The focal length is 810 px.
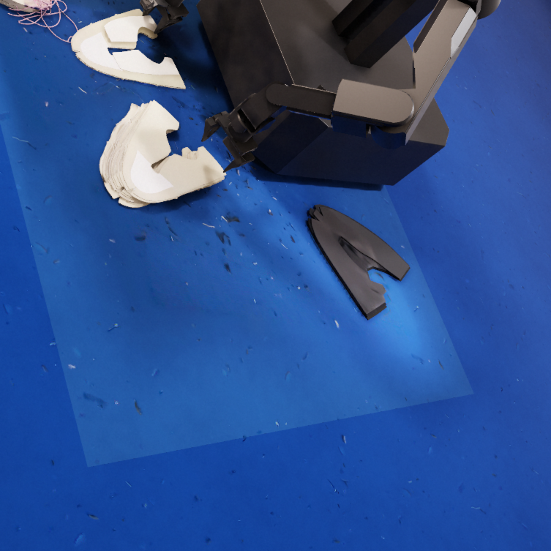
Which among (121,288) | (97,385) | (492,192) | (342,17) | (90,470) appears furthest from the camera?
(492,192)

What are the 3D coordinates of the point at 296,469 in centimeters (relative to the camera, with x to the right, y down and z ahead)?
(4.5, 41.7, 172.4)

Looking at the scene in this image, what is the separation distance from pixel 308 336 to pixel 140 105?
697 millimetres

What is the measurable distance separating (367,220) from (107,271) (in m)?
0.926

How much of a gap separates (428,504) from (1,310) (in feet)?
3.608

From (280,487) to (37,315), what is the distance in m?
0.612

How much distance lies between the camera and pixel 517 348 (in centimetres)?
251.3

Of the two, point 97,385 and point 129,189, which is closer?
point 97,385

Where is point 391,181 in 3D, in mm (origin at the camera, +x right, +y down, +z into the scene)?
(342, -276, 2394)

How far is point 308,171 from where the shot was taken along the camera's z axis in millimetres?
2144

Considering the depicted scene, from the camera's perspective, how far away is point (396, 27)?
209.3 centimetres

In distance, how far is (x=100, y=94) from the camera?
1893 mm

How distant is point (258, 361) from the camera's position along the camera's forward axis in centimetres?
180.4

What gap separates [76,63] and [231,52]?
431mm

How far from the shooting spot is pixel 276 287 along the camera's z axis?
1.957 meters

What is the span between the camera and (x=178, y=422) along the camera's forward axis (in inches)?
62.61

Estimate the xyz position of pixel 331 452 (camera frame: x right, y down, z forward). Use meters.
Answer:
(0.126, 0.399, 1.812)

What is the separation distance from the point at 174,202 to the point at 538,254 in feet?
5.114

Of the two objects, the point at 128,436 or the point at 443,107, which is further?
the point at 443,107

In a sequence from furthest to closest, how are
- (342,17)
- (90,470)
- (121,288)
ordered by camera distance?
(342,17) → (121,288) → (90,470)

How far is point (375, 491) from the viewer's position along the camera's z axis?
1.841 m

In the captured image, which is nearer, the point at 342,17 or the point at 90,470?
the point at 90,470

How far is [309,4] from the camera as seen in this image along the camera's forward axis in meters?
2.189
